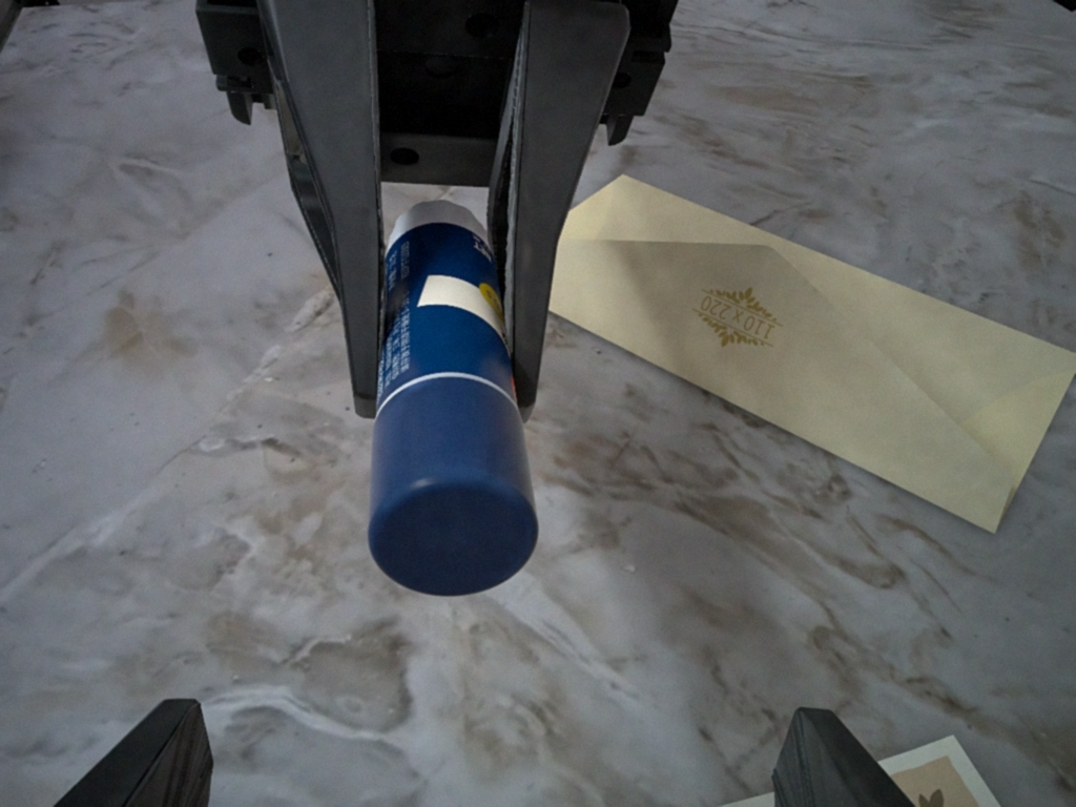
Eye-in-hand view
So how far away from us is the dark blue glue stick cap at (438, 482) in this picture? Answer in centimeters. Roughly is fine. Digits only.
13
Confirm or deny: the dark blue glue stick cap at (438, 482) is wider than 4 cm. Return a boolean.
False
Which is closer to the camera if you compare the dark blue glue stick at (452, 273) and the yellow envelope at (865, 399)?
dark blue glue stick
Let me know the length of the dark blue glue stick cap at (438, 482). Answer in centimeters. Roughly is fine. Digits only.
4
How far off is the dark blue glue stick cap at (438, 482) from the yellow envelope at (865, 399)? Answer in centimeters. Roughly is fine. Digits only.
22
